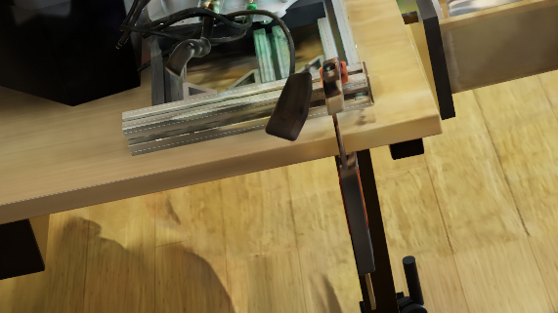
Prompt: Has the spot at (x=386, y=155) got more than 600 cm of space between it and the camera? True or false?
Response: false

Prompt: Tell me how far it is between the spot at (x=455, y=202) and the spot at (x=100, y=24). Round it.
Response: 119 cm

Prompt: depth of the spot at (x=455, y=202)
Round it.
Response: 275 cm

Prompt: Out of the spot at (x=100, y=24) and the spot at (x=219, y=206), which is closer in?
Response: the spot at (x=100, y=24)

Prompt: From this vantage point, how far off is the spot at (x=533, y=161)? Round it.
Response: 281 cm

